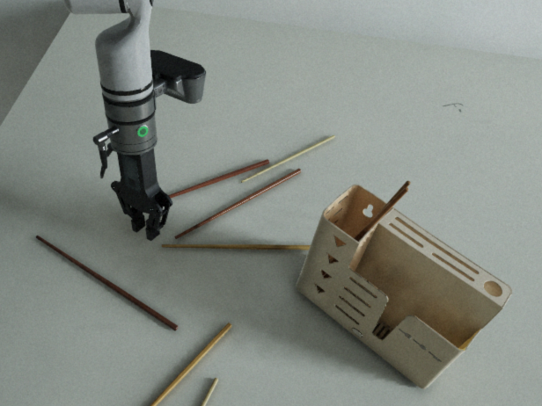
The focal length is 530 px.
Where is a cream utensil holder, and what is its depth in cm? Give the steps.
Position in the image: (419, 315)
Opposite edges: (319, 220), (471, 342)
Size in the image = √((471 - 319)² + (342 - 220)²) = 195 px
Physical size ≈ 22.2 cm
Distance = focal length × physical size / size in the image = 530 × 22.2 / 195 = 60.3 cm
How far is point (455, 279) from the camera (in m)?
0.570
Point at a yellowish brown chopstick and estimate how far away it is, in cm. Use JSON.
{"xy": [294, 248], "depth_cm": 77.4}
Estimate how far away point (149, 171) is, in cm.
65.2
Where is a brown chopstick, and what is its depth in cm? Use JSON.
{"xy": [203, 184], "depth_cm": 84.3}
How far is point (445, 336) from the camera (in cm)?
63.0
